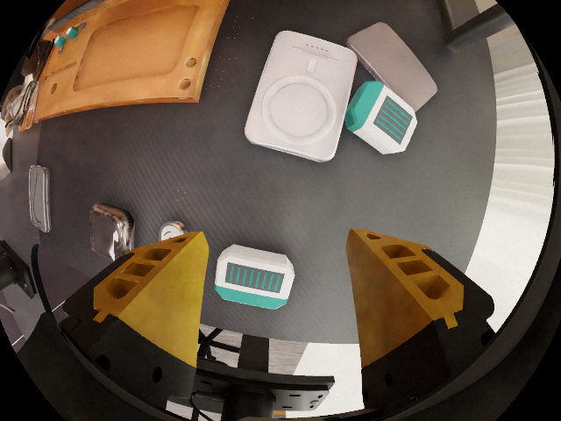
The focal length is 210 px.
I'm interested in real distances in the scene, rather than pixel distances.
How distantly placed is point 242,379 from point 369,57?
1.169 ft

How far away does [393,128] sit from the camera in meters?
0.13

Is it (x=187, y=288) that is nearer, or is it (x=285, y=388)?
(x=187, y=288)

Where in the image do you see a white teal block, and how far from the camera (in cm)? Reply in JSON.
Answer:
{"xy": [374, 112], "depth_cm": 12.7}

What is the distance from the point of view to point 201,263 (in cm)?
9.1

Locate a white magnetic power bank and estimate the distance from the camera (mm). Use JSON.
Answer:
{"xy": [281, 108], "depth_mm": 133}

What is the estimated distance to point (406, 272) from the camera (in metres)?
0.06

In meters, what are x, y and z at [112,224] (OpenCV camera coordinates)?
(-0.144, 0.012, 0.137)

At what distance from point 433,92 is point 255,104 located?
16.7 cm

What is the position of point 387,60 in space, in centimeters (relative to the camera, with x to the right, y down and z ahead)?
(9.4, -13.1, 13.1)

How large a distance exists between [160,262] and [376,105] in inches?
6.27

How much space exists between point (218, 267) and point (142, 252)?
8.2cm

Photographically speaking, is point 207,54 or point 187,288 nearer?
point 187,288

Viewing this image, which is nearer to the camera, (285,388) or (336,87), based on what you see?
(336,87)

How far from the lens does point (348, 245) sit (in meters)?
0.10

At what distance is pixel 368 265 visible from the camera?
0.234ft

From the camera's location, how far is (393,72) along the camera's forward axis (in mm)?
133

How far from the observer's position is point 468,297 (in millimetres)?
36

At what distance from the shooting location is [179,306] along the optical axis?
67 millimetres

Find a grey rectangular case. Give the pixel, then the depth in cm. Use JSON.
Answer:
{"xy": [46, 220], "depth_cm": 14.7}
